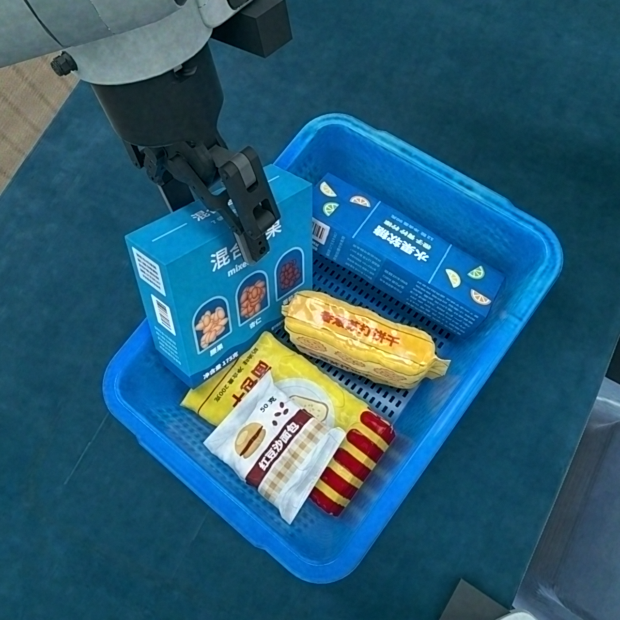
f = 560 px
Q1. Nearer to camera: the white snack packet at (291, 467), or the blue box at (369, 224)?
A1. the white snack packet

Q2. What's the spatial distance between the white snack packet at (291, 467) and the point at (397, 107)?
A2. 427 mm

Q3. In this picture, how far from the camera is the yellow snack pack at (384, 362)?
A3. 474 mm

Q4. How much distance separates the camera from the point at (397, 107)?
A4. 649 mm

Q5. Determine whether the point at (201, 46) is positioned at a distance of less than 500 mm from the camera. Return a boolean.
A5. true

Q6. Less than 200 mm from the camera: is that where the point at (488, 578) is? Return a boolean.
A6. false

